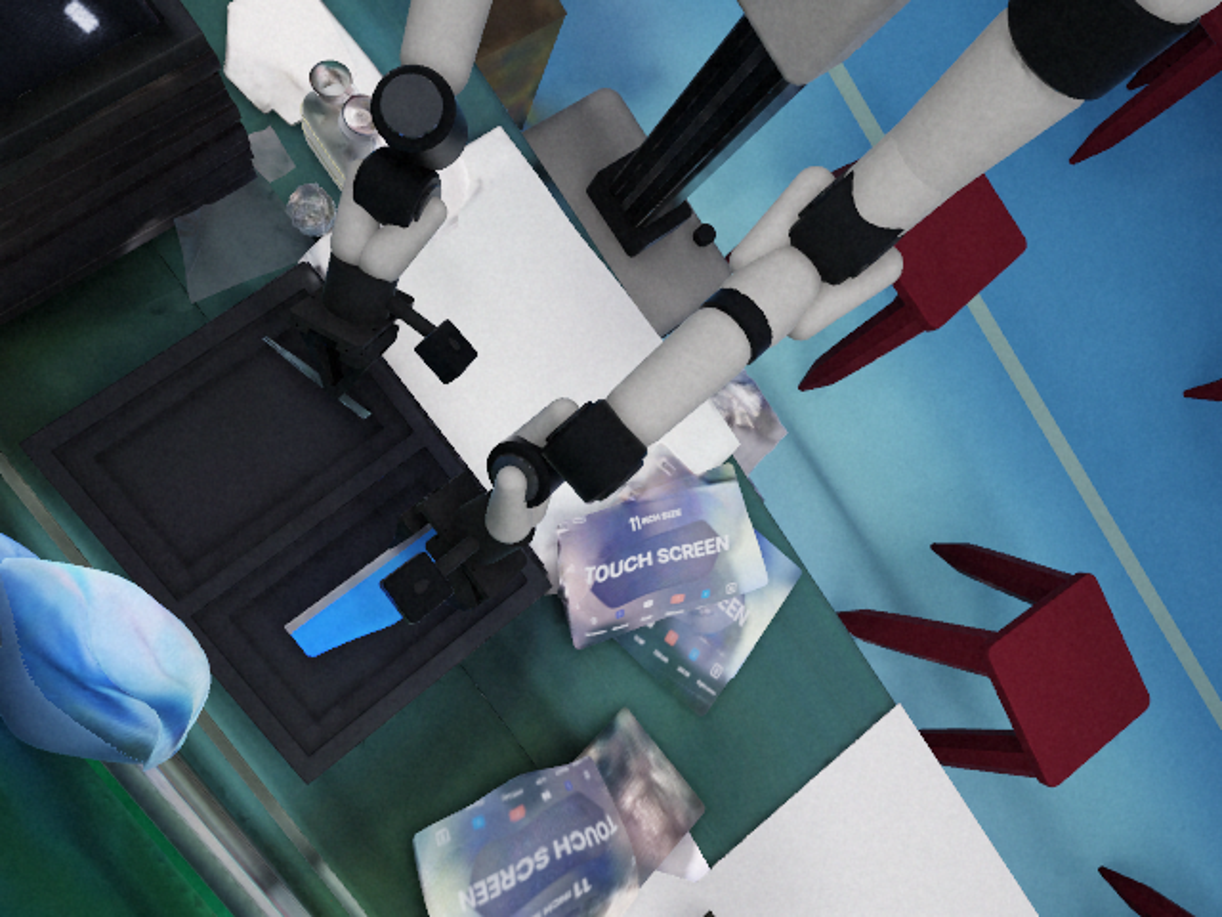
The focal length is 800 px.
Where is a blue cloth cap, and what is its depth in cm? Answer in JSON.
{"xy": [90, 669], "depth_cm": 51.7}
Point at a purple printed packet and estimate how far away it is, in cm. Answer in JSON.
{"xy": [676, 533], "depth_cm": 94.0}
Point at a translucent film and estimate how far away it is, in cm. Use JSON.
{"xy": [212, 239], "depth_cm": 80.9}
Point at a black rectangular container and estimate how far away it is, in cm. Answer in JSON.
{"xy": [84, 94], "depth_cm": 57.4}
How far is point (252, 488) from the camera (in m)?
0.765
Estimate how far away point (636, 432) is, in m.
0.601
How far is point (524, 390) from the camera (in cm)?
90.3
